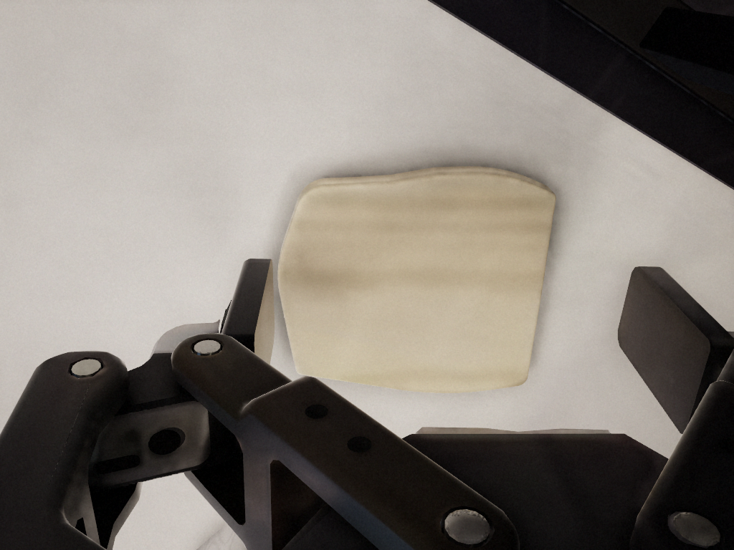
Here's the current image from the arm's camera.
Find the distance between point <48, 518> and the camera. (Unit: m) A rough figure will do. about 0.08 m
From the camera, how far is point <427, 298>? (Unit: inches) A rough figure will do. about 7 in
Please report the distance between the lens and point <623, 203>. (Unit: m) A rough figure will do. about 0.18 m
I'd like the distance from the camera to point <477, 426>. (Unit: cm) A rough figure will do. about 21 cm
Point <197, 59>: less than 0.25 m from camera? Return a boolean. true
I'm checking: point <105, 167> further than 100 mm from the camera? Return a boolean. true
